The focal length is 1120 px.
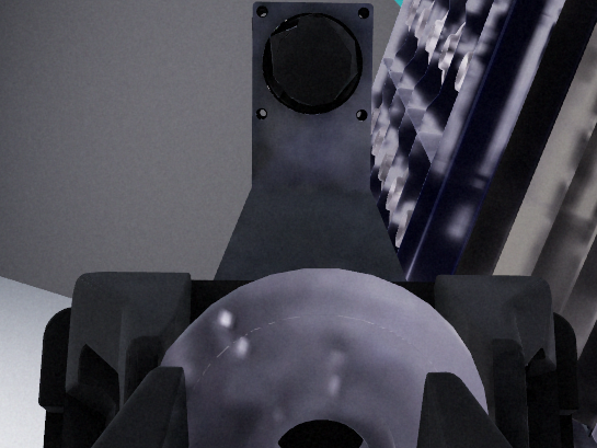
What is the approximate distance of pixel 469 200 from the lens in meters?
0.41

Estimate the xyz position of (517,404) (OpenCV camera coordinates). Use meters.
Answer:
(0.024, 0.020, 0.120)

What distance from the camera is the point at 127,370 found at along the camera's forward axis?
0.400ft

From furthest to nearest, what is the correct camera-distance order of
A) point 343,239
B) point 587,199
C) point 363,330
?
point 587,199 → point 343,239 → point 363,330

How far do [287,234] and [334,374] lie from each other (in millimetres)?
116

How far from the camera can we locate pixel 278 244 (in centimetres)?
23.2

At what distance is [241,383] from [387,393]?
1.6 cm

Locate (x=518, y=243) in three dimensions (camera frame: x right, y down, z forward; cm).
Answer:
(8.3, 0.7, 42.1)

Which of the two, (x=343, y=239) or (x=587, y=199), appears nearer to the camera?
(x=343, y=239)

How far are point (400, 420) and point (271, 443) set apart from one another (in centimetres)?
1.4

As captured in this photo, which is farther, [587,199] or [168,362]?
[587,199]

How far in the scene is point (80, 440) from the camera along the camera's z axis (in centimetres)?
18.8

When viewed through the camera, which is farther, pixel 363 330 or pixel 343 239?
pixel 343 239

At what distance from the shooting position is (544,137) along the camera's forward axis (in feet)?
1.32

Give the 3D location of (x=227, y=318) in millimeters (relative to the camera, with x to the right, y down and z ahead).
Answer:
(-8, 10, 120)

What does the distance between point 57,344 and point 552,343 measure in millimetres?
92

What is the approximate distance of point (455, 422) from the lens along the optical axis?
100mm

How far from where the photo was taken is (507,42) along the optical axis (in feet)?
1.30

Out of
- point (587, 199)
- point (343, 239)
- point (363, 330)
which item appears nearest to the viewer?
point (363, 330)

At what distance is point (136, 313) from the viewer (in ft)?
0.47

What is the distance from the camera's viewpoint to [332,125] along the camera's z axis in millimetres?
235

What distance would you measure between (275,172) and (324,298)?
11.8 cm
